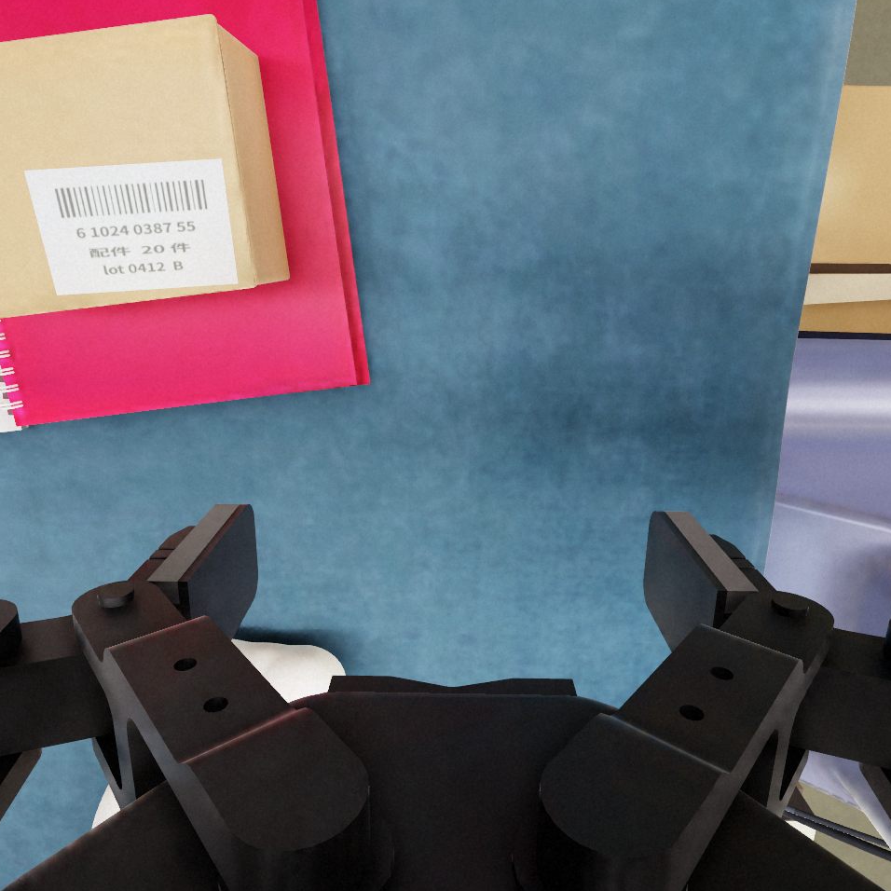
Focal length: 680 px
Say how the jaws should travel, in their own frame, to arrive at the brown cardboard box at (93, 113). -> Move 12.2 cm left, 10.6 cm up and 11.1 cm forward.
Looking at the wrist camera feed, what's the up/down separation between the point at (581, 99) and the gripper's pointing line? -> 12.3 cm up.
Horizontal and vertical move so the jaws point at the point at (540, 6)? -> Translate 3.7 cm right and 15.9 cm up.
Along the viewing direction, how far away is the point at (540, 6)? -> The depth is 28.5 cm.
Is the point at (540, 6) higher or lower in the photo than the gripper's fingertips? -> The point at (540, 6) is higher in the photo.
